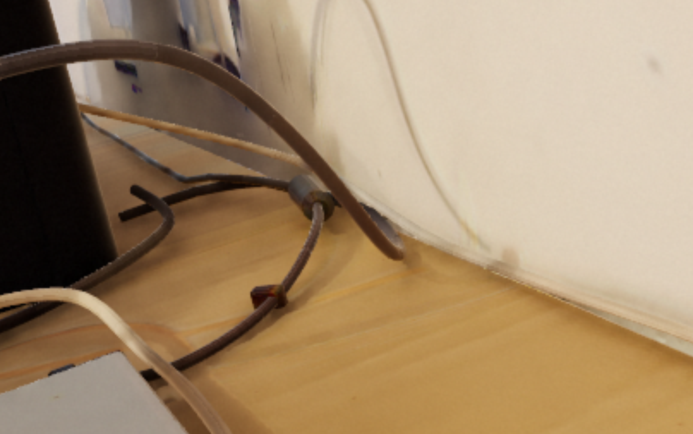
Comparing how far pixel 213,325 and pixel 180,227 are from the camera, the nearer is pixel 213,325.
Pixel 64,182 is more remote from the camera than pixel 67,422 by 14.4 centimetres.
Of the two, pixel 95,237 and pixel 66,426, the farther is pixel 95,237.
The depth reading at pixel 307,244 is 34.5 centimetres.
